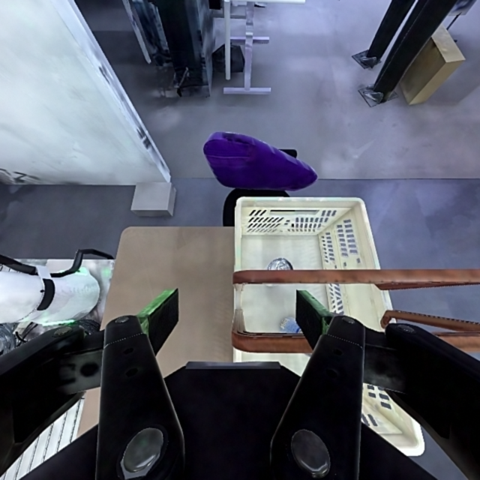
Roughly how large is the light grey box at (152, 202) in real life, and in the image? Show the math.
True size ~ 28.8 cm
Edges: (152, 215), (153, 182)
Size in the image = sqrt((153 - 152)**2 + (215 - 182)**2) = 33 px
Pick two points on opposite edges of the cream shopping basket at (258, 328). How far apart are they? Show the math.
True size ~ 25.2 cm
Edges: (233, 286), (443, 286)
Size in the image = 443 - 233 = 210 px
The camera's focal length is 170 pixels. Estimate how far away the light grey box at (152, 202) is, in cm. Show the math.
Distance = focal length * true size / size in the image = 170 * 28.8 / 33 = 148.4 cm
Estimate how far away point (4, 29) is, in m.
0.655
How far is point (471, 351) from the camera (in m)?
0.125
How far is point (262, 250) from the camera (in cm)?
49.5
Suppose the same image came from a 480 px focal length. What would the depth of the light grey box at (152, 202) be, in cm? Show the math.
Distance = focal length * true size / size in the image = 480 * 28.8 / 33 = 418.9 cm
